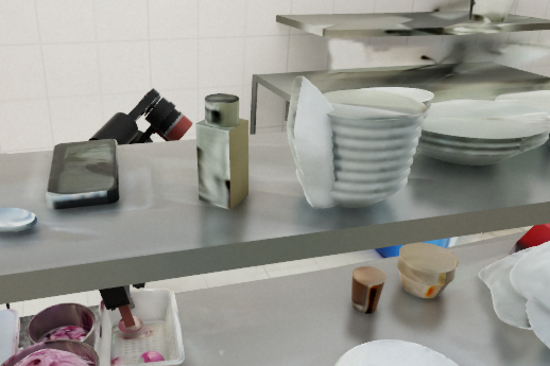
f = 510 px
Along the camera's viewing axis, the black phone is 572 mm out.
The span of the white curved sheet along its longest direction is 130 mm.
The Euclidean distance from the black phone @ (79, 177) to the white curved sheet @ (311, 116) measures 267 mm.
